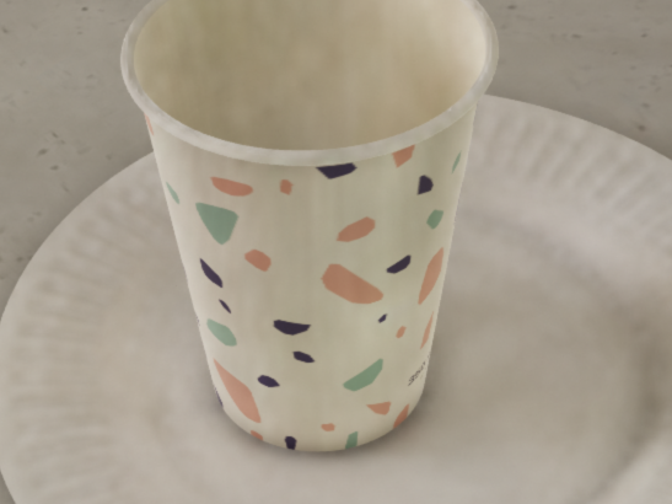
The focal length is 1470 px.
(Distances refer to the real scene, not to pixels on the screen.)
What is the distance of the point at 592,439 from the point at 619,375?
2.6cm

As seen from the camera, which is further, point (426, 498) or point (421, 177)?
point (426, 498)

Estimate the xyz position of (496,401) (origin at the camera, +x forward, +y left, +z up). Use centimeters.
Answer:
(40.9, -4.4, -4.1)

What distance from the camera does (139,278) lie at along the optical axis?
1.454 ft

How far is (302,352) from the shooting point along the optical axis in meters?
0.364

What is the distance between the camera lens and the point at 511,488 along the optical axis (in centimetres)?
38.5

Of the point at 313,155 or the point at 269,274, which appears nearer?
the point at 313,155

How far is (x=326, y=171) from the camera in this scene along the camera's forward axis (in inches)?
12.53

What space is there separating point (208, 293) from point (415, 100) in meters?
0.076

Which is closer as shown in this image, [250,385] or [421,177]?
[421,177]

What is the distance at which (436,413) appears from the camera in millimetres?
406

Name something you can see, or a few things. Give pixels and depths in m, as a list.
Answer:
- white speckled paper cup (331,328): 0.357 m

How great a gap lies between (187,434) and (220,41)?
0.107 meters

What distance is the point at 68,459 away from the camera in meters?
0.385

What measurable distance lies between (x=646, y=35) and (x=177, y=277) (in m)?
0.212

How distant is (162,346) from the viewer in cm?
42.7

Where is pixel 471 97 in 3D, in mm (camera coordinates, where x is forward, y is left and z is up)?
(327, -30, 34)

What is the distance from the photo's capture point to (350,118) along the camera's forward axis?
0.402m
